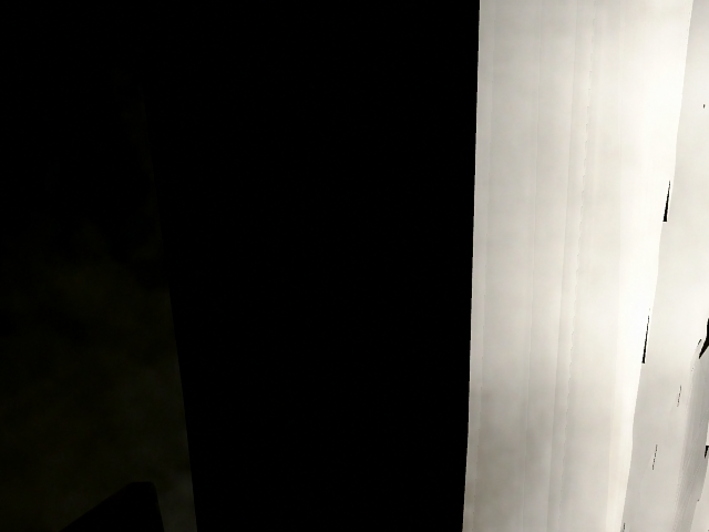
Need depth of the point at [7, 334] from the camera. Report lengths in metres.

0.117 m

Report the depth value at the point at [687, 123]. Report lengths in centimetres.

64.2 cm

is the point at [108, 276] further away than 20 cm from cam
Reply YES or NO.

NO

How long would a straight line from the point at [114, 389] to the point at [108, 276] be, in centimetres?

1.6 cm

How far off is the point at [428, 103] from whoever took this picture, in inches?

1.8 in

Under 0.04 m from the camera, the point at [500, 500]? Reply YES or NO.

NO

